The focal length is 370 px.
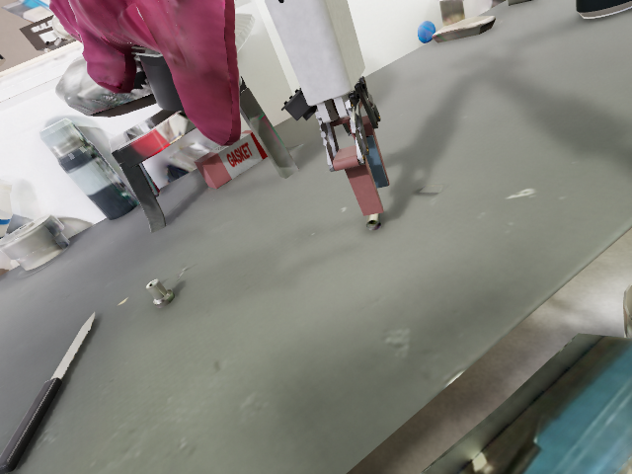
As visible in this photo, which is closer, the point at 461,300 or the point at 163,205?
the point at 461,300

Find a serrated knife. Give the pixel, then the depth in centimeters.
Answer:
(19,440), 31.7 centimeters

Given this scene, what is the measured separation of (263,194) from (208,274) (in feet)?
0.638

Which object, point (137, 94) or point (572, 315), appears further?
point (572, 315)

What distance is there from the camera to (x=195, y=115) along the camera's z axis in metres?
0.449

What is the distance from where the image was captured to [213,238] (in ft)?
1.749

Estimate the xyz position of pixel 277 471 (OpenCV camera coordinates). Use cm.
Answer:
(-2.3, 14.2, 22.2)

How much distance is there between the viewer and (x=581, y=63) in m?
0.546

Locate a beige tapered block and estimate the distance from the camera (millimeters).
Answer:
(467, 28), 940 millimeters

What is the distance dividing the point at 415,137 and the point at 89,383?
513mm

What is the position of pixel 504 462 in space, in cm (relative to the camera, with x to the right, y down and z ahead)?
(30.5, 36.6, 59.6)

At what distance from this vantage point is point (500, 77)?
0.627 metres

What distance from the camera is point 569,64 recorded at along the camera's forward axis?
22.05 inches

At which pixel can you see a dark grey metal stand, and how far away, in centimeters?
(155, 137), 59.0 centimeters

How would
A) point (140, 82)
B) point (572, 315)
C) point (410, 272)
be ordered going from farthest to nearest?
point (572, 315)
point (140, 82)
point (410, 272)

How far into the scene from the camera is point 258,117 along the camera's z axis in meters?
0.590

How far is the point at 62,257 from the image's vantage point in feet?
2.403

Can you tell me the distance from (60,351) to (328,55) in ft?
1.456

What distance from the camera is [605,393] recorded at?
62.6 centimetres

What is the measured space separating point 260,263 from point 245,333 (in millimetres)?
108
